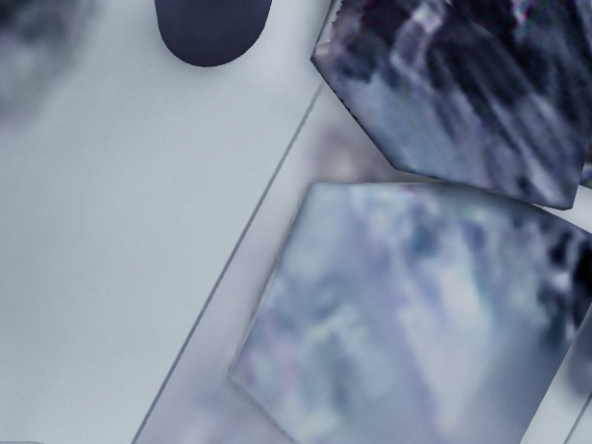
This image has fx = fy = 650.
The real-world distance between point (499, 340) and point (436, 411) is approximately 7.3 centimetres.
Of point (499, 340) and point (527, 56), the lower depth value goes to point (527, 56).
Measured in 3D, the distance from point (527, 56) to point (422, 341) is 21.6 centimetres.
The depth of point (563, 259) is 50.9 centimetres.
